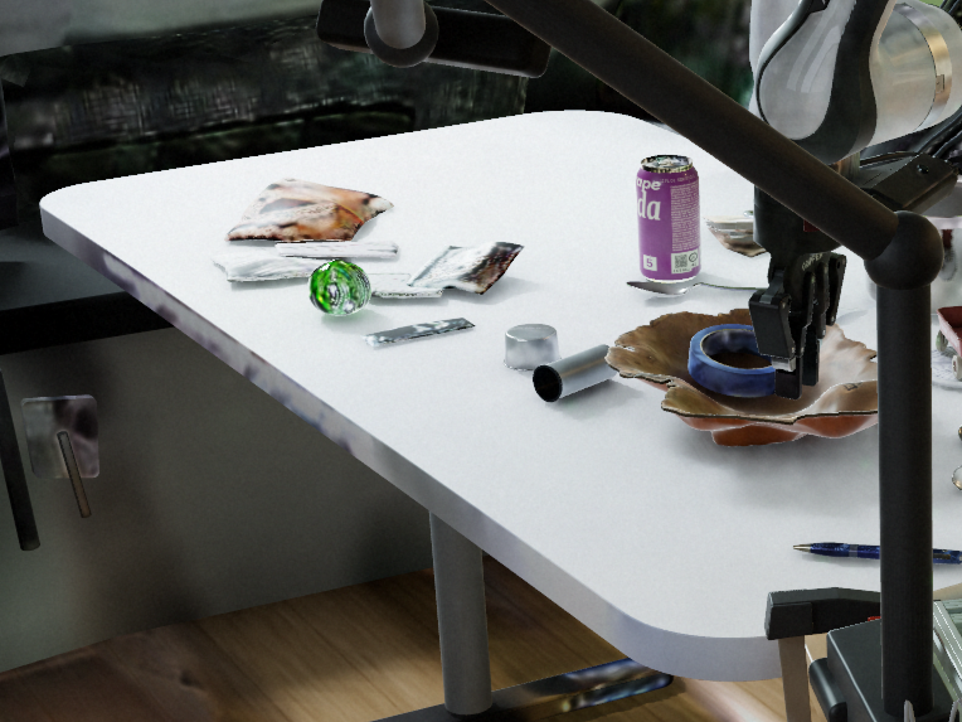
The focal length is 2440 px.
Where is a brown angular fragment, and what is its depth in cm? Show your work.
Location: (275, 214)
Opposite edges: (245, 209), (388, 209)
Size in the image = 388 - 245 = 143 px
Actual size: about 16.2 cm
Distance = focal length * actual size / size in the image = 2440 * 16.2 / 143 = 276.4 cm
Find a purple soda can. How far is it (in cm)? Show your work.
Location: (656, 175)
Opposite edges: (666, 155), (670, 282)
Size in the image = sqrt((670 - 666)^2 + (282 - 155)^2) = 127 px
Actual size: about 13.1 cm
Distance = focal length * actual size / size in the image = 2440 * 13.1 / 127 = 251.7 cm
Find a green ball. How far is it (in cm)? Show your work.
Location: (349, 285)
Opposite edges: (311, 274), (367, 302)
Size in the image = sqrt((367 - 311)^2 + (302 - 274)^2) = 63 px
Actual size: about 6.2 cm
Distance = focal length * actual size / size in the image = 2440 * 6.2 / 63 = 240.1 cm
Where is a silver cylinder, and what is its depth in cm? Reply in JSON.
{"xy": [545, 386], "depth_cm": 223.4}
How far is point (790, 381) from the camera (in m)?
1.963
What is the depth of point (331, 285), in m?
2.432
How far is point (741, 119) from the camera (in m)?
1.338
